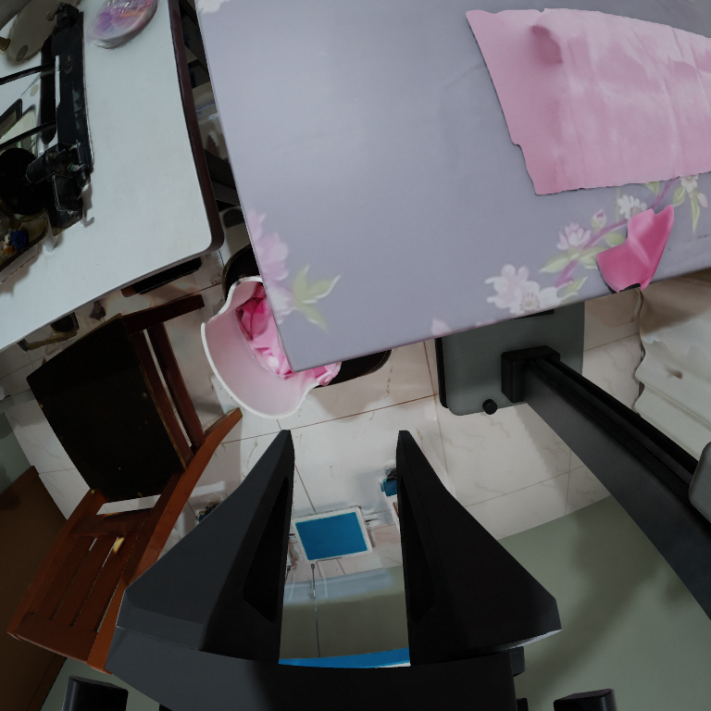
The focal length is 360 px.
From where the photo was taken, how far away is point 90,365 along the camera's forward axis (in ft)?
2.299

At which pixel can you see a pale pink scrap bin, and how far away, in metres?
(217, 342), 0.454 metres

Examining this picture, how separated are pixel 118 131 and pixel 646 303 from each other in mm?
1553

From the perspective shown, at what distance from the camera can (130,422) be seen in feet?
2.446

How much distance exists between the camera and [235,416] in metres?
1.162

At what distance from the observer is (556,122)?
0.439 ft

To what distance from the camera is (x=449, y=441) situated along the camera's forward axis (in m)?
1.274

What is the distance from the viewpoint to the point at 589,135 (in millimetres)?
135

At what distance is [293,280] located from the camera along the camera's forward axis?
0.162 m

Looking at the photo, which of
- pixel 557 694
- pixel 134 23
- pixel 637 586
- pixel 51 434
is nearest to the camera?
pixel 134 23

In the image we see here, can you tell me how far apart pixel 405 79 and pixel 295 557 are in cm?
173.2

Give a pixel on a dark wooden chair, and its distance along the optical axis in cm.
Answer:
(118, 434), 75.7 cm

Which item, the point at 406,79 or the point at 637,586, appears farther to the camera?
the point at 637,586

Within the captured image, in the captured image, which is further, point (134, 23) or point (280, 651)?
point (280, 651)

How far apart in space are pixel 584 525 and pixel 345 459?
1.191 metres

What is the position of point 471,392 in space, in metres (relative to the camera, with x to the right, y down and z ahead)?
(0.337, 0.106, 0.999)

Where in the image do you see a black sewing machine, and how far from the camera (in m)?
[17, 157], 0.209 m

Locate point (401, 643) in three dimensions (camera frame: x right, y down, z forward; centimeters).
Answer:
(17.9, 112.9, 107.8)

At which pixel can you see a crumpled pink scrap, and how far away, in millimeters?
(639, 247), 149 millimeters

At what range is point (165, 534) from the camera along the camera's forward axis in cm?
62.4

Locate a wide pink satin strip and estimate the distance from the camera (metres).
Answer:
[627, 86], 0.122 metres

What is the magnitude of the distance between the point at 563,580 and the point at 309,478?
1154 mm
